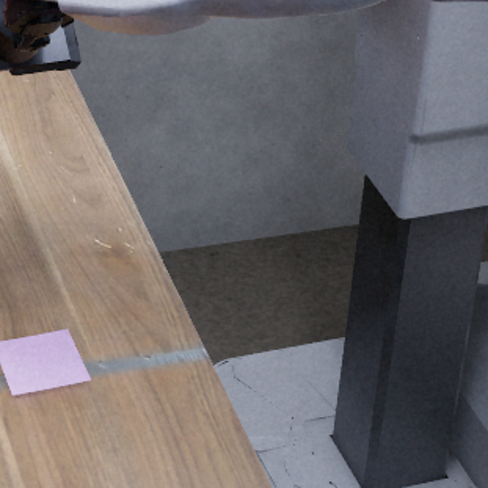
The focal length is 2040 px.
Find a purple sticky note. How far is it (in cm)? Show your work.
Pixel: (30, 371)
Endpoints: (3, 369), (78, 354)
Span in the image = sqrt((78 - 3)^2 + (369 - 354)^2) = 76 px
True span: about 7.5 cm
Depth = focal length * true span / span in the image = 2040 * 7.5 / 76 = 201.3 cm
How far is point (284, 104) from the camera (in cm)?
345.2
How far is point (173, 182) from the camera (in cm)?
347.8
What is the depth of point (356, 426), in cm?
270.7
